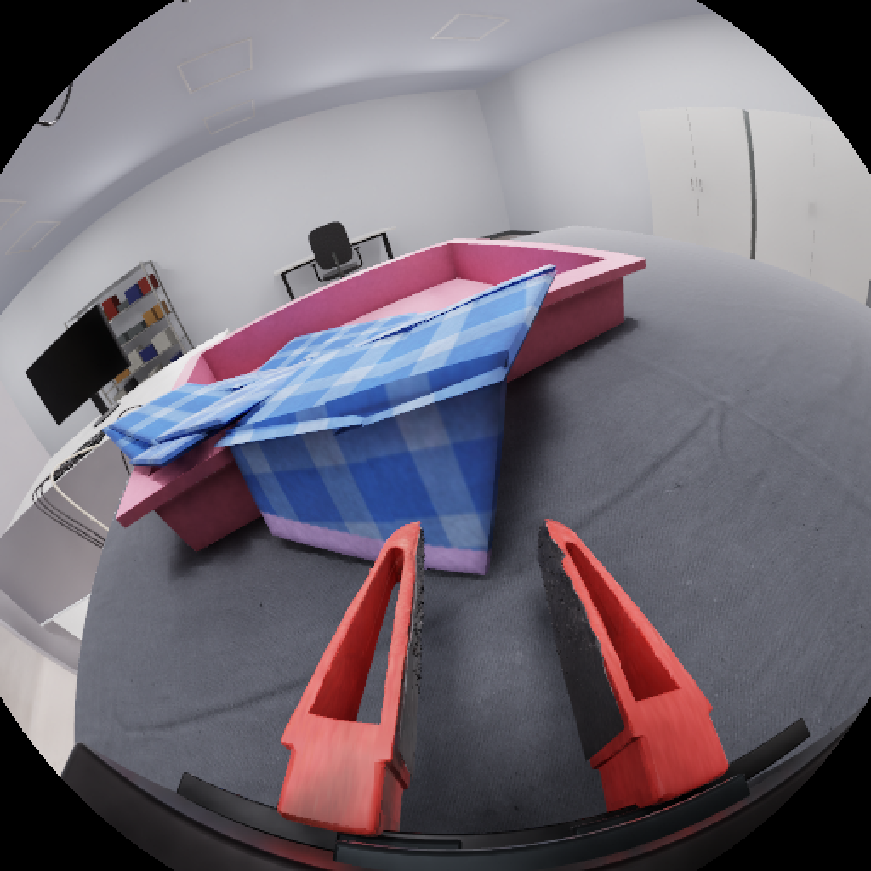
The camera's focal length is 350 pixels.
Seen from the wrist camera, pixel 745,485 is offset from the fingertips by 12.8 cm to the right.
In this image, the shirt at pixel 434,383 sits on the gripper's left.
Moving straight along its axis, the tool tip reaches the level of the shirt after 1.5 cm.
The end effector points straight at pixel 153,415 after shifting 20.6 cm to the left and 0.4 cm up.
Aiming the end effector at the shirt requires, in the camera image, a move up.
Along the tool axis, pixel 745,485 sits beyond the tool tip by 2.3 cm.
